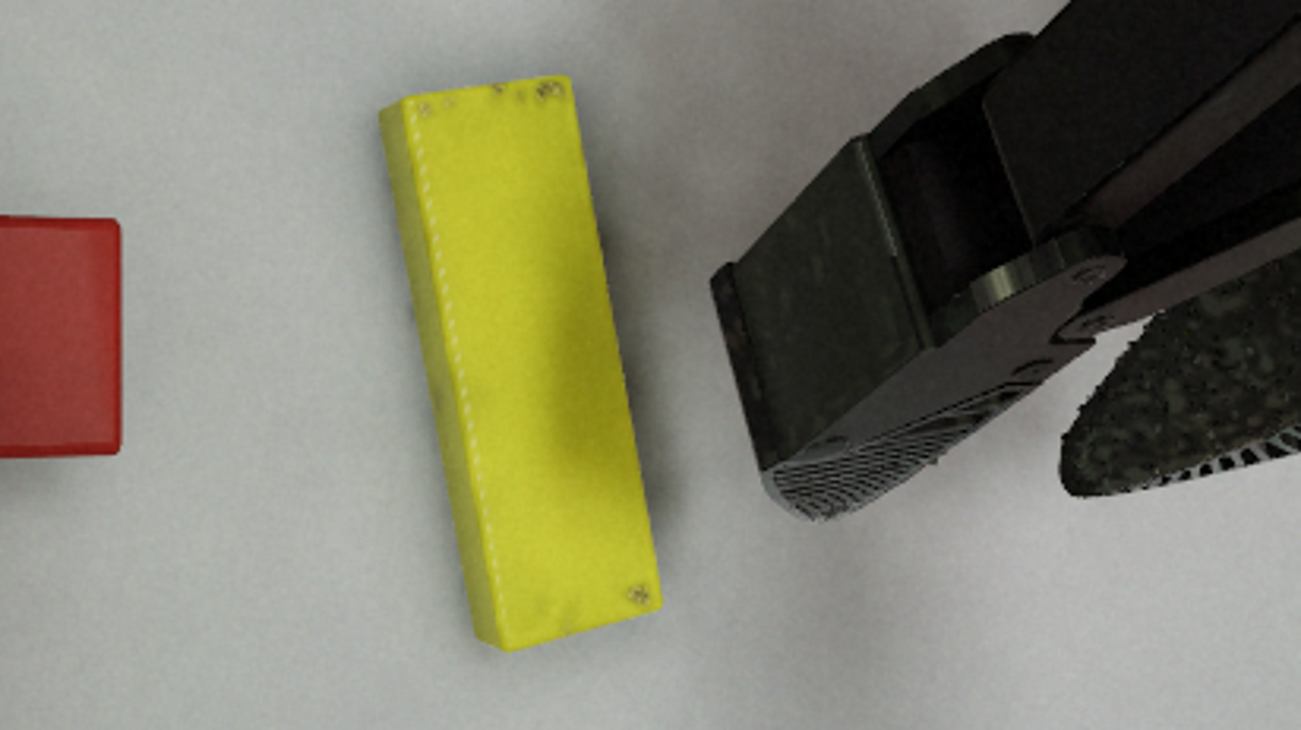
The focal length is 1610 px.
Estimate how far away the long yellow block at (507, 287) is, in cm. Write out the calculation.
Real size ≈ 9.1 cm
Endpoints: (471, 85), (571, 634)
Apparent size = √((571 - 471)² + (634 - 85)²) = 558 px
Depth = focal length × real size / apparent size = 1610 × 9.1 / 558 = 26.3 cm
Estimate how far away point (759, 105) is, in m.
0.30
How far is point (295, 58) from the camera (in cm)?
26.4
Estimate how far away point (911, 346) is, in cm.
17.2
